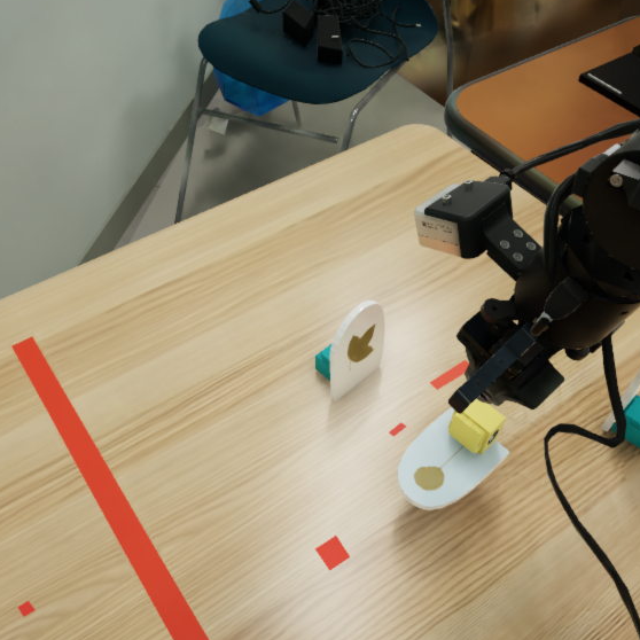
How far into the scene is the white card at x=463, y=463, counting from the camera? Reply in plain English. Around 520 mm.
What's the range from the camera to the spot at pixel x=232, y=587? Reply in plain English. Maybe 503 mm.
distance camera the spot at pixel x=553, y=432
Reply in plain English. It's roughly 388 mm from the lens.
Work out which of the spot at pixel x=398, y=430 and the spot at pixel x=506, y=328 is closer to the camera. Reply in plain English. It's the spot at pixel x=506, y=328.
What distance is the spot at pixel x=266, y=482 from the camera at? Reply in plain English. 559 mm from the camera.
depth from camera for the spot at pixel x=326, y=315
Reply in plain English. 676 mm, roughly.
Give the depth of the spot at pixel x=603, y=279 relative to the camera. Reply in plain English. It's about 333 mm away.
